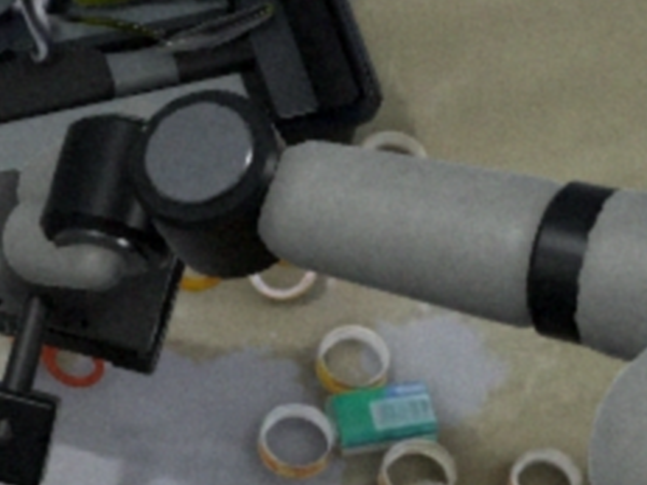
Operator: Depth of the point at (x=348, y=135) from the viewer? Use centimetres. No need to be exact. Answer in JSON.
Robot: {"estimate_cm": 183}
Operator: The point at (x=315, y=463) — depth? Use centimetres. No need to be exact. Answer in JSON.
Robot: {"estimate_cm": 179}
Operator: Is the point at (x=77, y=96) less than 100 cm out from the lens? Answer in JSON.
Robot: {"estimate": false}
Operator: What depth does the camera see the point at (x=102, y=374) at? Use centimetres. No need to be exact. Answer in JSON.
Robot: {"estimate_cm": 181}
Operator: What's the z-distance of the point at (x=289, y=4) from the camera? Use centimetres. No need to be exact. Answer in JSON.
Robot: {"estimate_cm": 191}
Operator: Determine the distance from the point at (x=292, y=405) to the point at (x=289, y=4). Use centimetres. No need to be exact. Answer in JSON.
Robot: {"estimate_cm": 23}
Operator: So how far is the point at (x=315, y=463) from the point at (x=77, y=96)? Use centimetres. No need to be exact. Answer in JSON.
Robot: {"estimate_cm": 23}
